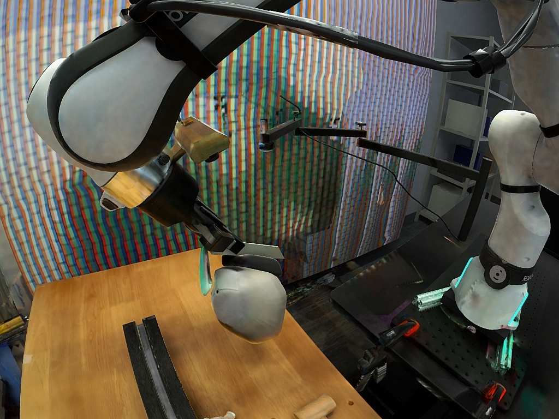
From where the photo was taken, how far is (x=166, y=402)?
32.9 centimetres

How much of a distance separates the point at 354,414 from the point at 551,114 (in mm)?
536

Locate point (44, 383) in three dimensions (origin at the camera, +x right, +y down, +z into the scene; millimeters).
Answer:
(-440, 326, 326)

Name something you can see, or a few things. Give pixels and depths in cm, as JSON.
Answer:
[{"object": "black grooved rail", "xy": [153, 365], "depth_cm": 38.4}, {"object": "rounded grey shell", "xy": [256, 318], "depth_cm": 38.6}]

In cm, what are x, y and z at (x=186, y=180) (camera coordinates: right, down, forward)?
(-11.1, -3.5, 32.7)

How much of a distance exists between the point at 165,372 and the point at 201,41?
1.441 ft

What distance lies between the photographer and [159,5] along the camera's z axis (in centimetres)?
10.4

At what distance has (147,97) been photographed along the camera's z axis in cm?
14.8

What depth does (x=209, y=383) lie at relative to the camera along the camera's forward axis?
41.3cm

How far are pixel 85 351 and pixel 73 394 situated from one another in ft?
0.337

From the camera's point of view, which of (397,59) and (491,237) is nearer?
(397,59)

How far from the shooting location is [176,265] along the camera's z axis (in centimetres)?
69.7

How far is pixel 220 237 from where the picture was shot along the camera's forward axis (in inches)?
13.23

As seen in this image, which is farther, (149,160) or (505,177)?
(505,177)

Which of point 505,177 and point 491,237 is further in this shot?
point 491,237

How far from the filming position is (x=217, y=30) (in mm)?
142

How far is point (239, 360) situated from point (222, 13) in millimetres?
515

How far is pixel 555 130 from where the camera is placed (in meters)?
0.240
